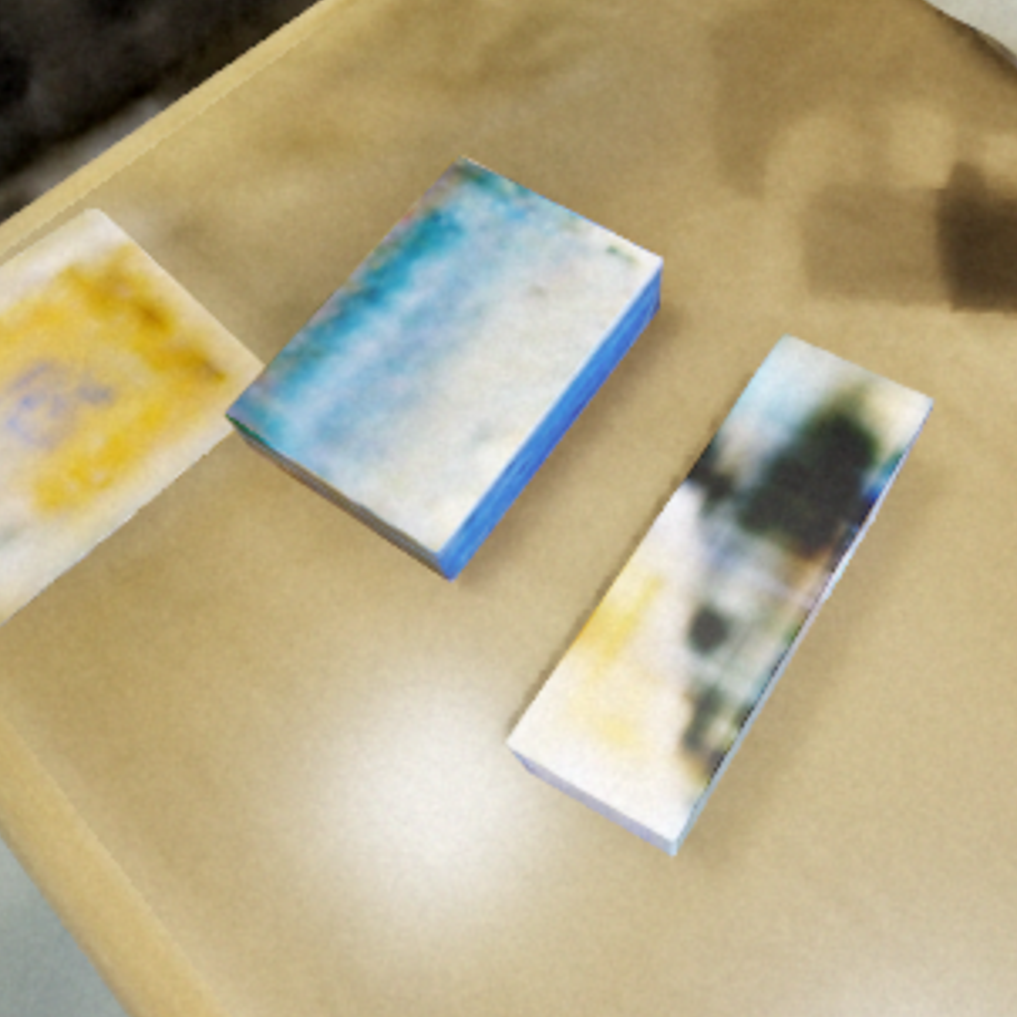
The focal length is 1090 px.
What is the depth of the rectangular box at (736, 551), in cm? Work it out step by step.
Actual size ≈ 12.4 cm
Edge pixels: (586, 808), (849, 360)
Apparent size = √((849 - 586)² + (808 - 360)²) = 519 px
Depth = focal length × actual size / apparent size = 1090 × 12.4 / 519 = 26.0 cm
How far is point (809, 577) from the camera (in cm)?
25.3
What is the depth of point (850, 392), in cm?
27.6
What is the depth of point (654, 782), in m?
0.231
